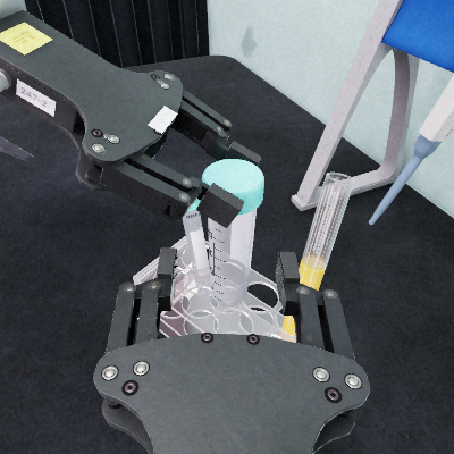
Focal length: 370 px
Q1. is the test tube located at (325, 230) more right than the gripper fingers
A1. yes

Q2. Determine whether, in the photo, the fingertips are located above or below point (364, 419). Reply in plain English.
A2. The fingertips appear above point (364, 419) in the photo.

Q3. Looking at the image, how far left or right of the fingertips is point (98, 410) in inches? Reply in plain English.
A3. The left/right gap between the gripper fingers and point (98, 410) measures 4.0 inches to the left.

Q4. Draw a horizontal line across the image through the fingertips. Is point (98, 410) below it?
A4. Yes.

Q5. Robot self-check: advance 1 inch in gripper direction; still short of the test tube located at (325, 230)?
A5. yes

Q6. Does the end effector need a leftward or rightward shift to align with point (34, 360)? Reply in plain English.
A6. Measured against the claw, point (34, 360) lies left.

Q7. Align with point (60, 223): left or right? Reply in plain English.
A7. Measured against the claw, point (60, 223) lies left.

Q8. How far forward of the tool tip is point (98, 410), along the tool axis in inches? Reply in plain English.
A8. Along the tool axis, point (98, 410) sits beyond the tool tip by 0.8 inches.

